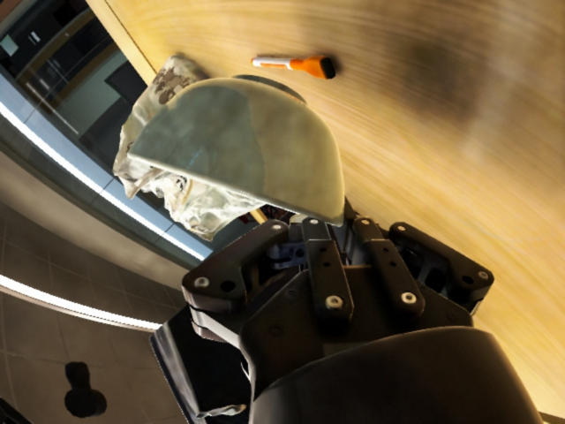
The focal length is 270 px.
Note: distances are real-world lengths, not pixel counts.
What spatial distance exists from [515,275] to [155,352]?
0.511 metres

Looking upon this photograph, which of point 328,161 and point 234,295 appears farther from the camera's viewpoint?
point 328,161

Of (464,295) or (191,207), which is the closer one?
(464,295)

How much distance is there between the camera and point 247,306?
372 millimetres

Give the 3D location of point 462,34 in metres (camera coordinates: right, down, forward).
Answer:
(0.087, -0.086, 0.087)

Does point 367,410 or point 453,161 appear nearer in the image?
point 367,410

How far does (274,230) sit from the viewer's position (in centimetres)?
11.9

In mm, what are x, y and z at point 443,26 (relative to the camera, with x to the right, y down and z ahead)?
(80, -92, 92)

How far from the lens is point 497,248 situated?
172mm

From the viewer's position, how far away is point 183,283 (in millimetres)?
85

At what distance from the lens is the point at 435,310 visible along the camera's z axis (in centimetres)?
7.8

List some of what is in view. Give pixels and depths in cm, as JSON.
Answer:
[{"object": "marker", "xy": [283, 62], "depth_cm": 21.7}, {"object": "bowl", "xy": [252, 131], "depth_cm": 9.6}]

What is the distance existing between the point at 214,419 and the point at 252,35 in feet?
1.574

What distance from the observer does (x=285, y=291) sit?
3.46 inches

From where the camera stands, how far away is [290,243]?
0.122 meters

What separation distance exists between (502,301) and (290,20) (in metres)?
0.344

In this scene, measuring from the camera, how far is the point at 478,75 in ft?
0.319

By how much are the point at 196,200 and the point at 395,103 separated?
372 mm
